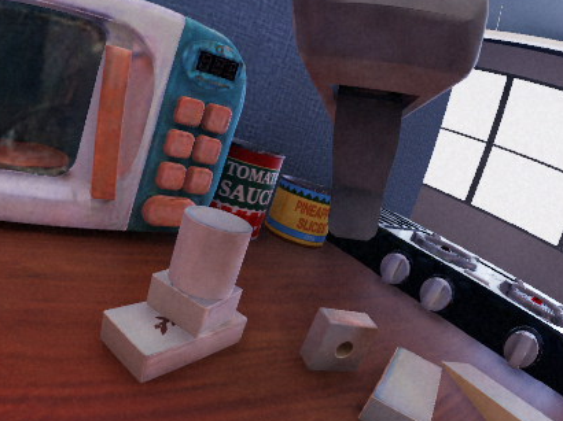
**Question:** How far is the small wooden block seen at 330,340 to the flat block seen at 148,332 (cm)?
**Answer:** 8.3

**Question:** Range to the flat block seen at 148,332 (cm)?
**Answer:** 13.1

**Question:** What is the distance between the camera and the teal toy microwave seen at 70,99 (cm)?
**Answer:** 18.7

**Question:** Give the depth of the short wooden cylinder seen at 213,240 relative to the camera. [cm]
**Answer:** 13.4

